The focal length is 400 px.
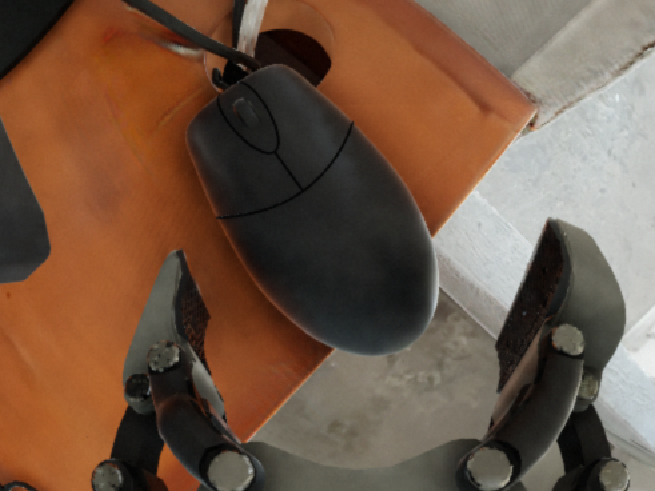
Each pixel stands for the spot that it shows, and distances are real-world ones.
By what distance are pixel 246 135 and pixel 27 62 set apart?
0.146 m

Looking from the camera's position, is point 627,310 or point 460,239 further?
point 627,310

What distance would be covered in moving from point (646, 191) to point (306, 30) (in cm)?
121.7

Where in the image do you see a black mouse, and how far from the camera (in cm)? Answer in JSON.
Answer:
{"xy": [306, 207], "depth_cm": 11.1}

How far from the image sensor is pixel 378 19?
0.487 feet

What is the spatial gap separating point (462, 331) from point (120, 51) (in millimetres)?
893

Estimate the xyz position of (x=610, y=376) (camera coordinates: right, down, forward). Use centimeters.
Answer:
(47.8, 23.1, 53.2)

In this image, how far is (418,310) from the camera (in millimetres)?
122

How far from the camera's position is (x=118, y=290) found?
0.148m

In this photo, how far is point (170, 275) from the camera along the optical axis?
0.109 meters

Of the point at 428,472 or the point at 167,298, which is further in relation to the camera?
the point at 167,298

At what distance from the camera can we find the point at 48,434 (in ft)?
0.483

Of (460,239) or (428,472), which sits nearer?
(428,472)

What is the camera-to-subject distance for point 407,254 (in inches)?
4.56

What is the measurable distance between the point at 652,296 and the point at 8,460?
1.389 meters

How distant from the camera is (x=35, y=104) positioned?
0.148 metres

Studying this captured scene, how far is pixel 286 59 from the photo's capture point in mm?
191

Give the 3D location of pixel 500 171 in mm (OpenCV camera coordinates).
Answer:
(430, -184, 912)
